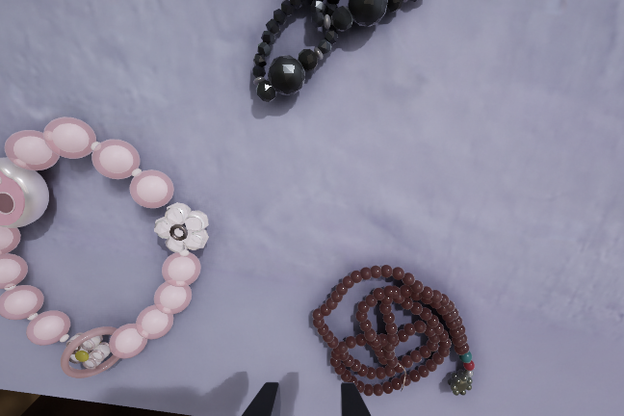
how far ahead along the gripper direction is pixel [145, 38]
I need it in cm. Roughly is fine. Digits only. 3
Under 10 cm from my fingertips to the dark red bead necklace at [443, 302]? yes
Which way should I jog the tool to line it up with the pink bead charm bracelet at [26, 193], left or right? left
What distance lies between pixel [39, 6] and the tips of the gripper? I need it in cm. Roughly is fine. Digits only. 14
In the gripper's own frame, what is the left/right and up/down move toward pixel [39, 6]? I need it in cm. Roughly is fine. 8 left / 11 up
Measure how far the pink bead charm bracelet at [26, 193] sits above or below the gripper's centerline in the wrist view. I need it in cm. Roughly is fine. 6 up
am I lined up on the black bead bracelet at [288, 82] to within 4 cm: no
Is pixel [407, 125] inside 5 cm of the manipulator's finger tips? no
